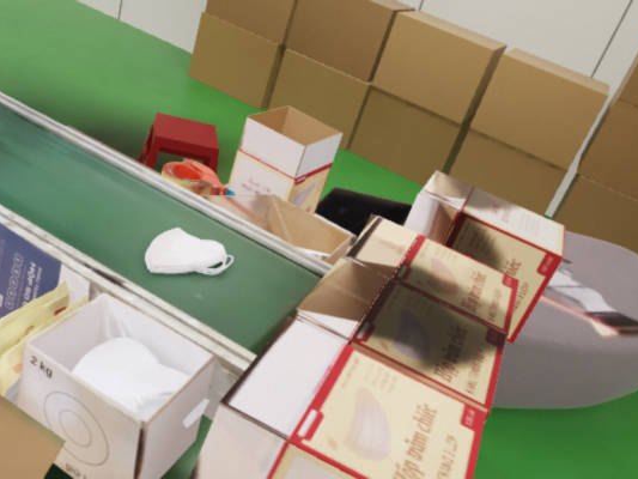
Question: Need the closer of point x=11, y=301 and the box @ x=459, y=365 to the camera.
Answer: box @ x=459, y=365

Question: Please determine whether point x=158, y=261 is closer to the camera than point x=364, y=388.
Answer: No

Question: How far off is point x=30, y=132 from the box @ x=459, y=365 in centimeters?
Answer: 98

